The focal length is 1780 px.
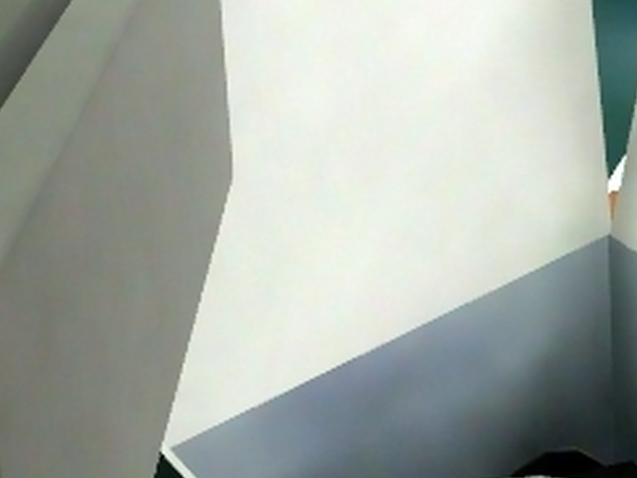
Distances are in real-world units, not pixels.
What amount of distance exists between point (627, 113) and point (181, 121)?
1.237 feet

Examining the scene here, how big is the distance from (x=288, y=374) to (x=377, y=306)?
0.039 ft

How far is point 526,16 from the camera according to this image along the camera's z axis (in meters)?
0.181

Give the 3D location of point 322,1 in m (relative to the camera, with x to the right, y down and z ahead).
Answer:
(0.000, -0.022, 0.168)

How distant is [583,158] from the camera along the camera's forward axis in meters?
0.192

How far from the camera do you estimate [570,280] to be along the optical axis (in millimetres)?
198

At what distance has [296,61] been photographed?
0.555 feet

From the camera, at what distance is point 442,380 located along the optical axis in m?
0.194

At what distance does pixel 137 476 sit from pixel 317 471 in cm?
11.5

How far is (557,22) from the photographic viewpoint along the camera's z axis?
0.184 metres

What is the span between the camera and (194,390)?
17.6 centimetres

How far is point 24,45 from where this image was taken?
7.3cm

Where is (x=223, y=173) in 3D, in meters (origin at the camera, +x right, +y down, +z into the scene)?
(-0.006, -0.004, 0.110)

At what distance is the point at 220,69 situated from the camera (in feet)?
0.361

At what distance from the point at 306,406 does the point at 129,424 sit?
111mm

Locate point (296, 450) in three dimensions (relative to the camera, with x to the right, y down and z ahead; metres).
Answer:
(-0.002, 0.022, 0.187)
